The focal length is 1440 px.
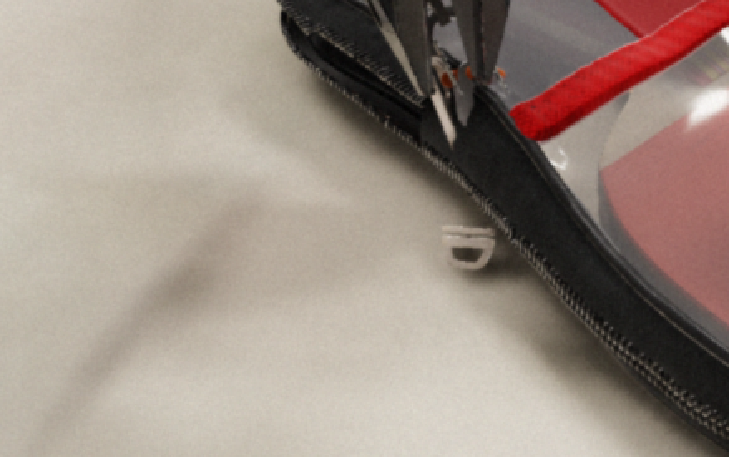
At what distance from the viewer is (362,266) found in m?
0.31

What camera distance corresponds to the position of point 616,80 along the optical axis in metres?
0.31

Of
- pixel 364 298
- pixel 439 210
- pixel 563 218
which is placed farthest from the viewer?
pixel 439 210

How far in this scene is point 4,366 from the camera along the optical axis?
0.976 ft

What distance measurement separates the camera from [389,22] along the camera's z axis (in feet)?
0.97

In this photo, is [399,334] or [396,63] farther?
[396,63]

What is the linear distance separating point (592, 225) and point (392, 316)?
4.8 cm

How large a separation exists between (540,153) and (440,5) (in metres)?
0.05

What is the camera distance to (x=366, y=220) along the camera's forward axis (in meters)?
0.33

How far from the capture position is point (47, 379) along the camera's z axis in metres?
0.29

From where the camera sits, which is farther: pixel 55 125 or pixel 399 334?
pixel 55 125

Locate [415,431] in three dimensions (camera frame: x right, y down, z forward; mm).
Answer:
(10, 38, 272)

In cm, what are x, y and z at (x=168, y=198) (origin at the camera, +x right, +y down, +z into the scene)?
(-4.5, -0.7, 33.8)

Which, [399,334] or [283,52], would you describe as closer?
[399,334]

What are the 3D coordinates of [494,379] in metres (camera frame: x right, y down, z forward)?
(0.025, 0.029, 0.281)

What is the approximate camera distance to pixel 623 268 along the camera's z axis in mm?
267

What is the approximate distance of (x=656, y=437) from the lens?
0.870 feet

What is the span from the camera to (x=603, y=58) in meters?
0.32

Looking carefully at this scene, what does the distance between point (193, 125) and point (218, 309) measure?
71 mm

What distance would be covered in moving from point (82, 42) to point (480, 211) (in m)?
0.14

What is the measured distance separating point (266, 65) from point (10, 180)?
73 mm

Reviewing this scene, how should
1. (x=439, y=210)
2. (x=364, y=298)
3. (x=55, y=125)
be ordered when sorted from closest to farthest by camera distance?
(x=364, y=298) → (x=439, y=210) → (x=55, y=125)

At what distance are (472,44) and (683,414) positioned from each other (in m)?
0.09
